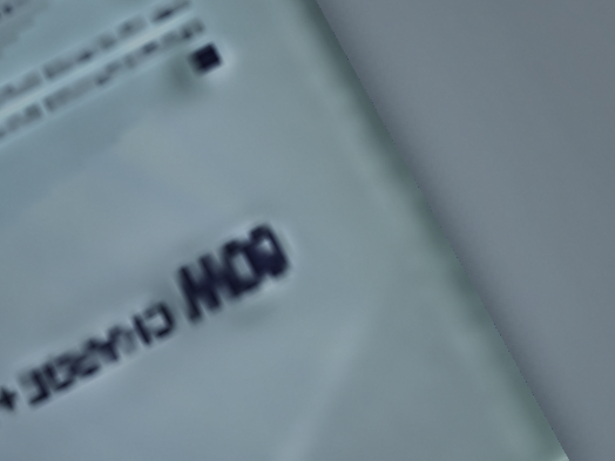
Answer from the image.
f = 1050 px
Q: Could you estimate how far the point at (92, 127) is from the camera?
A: Roughly 12.6 centimetres.
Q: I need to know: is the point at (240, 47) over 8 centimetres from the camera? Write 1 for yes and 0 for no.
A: 1
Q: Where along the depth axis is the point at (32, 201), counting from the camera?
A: Its depth is about 12.6 centimetres.
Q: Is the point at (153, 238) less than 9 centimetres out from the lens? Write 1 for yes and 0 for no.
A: 0
